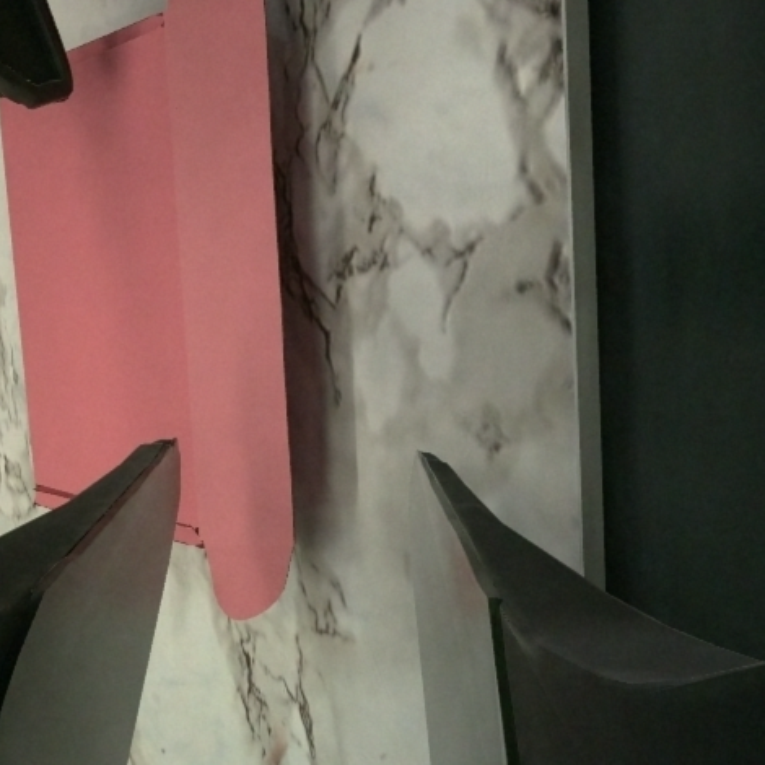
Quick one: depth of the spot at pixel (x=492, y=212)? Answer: 16.0 centimetres.
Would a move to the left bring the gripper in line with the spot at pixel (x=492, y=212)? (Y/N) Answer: N.
